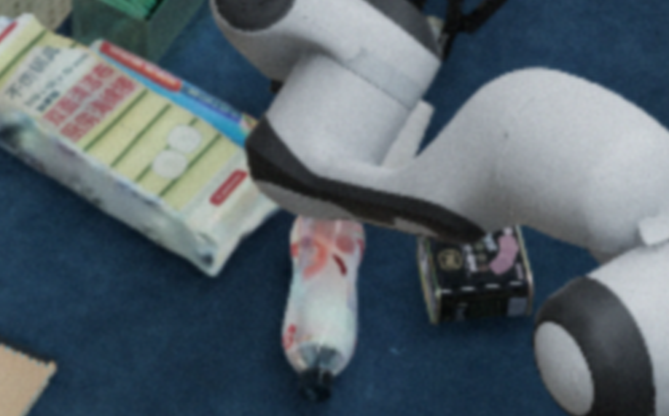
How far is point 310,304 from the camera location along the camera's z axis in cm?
289.3

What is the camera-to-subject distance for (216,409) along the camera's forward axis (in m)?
2.895

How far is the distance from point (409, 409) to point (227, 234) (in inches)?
9.43

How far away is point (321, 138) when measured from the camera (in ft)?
7.789

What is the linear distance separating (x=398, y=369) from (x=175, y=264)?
0.241 m

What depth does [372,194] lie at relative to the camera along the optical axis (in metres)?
2.300

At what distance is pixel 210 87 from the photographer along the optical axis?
3.141 metres

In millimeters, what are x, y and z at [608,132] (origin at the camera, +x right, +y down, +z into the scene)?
(185, -51, 2130)

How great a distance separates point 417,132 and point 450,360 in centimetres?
23.6

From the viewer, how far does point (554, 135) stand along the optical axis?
7.055ft

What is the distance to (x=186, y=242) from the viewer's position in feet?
9.758

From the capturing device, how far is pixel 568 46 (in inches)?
125.80

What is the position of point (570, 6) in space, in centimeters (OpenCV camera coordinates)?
(24.2, -20.7, 323.0)
